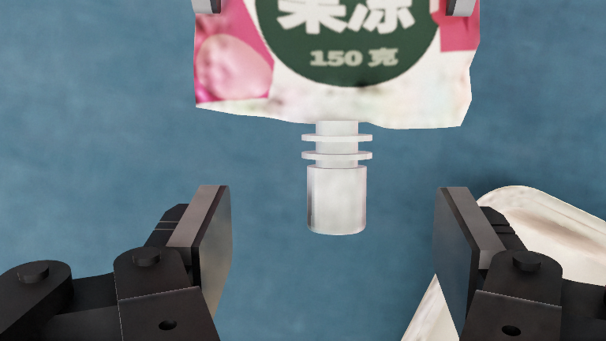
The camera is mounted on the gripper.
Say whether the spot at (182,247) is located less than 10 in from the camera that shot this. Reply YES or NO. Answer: YES
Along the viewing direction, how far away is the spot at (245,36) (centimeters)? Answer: 17.0 cm.
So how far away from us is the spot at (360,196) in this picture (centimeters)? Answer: It's roughly 17.2 cm from the lens.
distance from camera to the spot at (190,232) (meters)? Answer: 0.126 m, roughly.
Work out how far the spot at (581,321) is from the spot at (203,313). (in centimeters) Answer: It's about 6.3 cm.
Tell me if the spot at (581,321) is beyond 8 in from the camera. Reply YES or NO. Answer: NO
